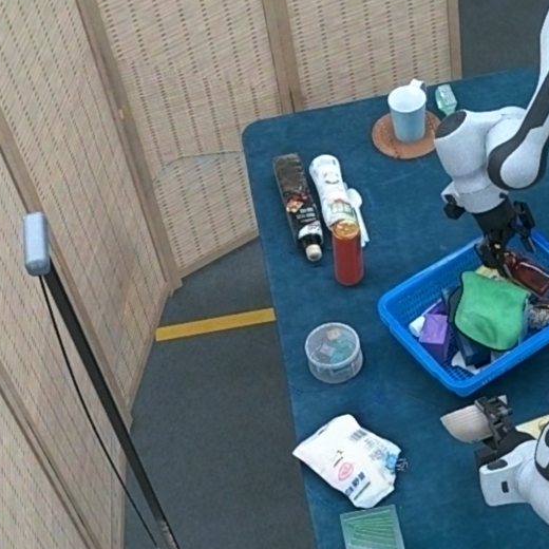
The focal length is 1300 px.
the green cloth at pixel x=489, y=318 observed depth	2.37 metres.
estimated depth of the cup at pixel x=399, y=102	2.84 metres.
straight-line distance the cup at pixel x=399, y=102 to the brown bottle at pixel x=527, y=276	0.58 metres.
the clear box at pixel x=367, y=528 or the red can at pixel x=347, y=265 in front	The clear box.
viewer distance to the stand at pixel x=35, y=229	1.58 metres.
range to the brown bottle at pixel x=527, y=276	2.45 metres.
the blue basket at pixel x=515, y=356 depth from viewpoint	2.33 metres.
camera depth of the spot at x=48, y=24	2.74 metres.
